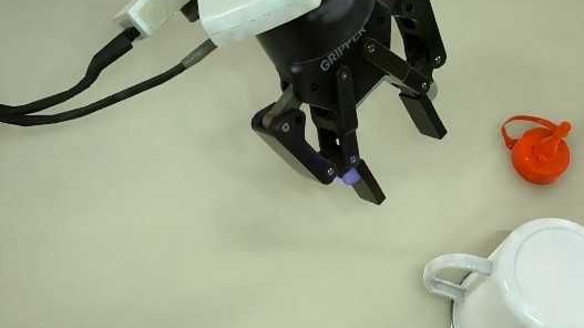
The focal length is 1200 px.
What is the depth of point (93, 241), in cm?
79.1
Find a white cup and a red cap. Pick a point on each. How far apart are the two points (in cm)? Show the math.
White cup: at (561, 289), depth ≈ 76.0 cm
Red cap: at (541, 146), depth ≈ 88.5 cm
Difference in the image plane ≈ 9.8 cm
Depth difference = 88.5 - 76.0 = 12.5 cm
Distance = sqrt(difference in the image plane^2 + depth difference^2) = sqrt(9.8^2 + 12.5^2) = 15.9 cm
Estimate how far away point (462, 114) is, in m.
0.908
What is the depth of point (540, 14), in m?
0.970
